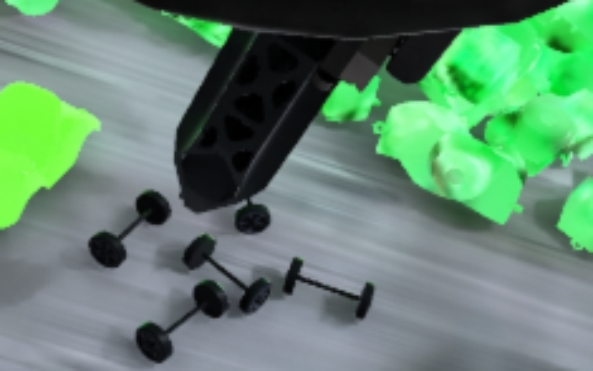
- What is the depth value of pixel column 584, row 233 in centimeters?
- 35.3 centimetres.
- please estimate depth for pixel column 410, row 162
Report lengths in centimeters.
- 37.1 centimetres.
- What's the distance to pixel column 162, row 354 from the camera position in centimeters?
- 27.2 centimetres.
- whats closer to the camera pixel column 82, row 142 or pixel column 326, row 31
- Pixel column 326, row 31.
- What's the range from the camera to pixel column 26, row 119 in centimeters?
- 32.4 centimetres.
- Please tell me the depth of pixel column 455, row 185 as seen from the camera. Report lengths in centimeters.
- 35.0 centimetres.
